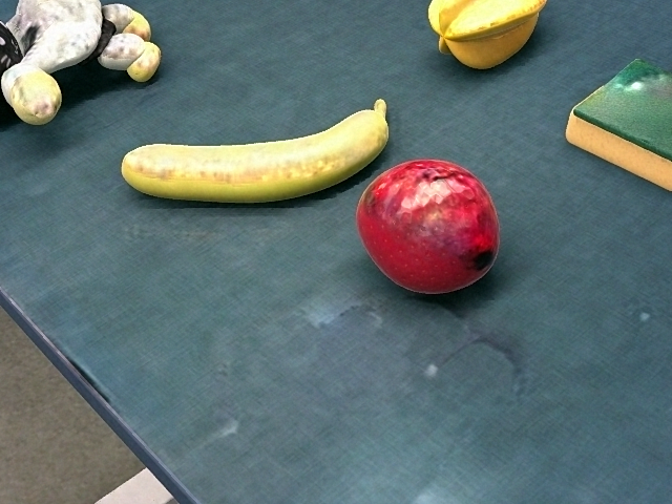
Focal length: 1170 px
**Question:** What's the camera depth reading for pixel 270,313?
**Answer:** Around 27.3 inches.

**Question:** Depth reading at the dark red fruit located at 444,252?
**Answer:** Around 25.2 inches.

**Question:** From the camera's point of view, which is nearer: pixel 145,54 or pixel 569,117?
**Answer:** Pixel 569,117.

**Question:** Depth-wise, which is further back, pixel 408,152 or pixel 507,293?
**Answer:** Pixel 408,152.

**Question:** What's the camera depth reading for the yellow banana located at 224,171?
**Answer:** Around 29.7 inches.

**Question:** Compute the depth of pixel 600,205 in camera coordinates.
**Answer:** Around 28.5 inches.

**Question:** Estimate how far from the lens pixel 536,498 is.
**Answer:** Around 22.4 inches.

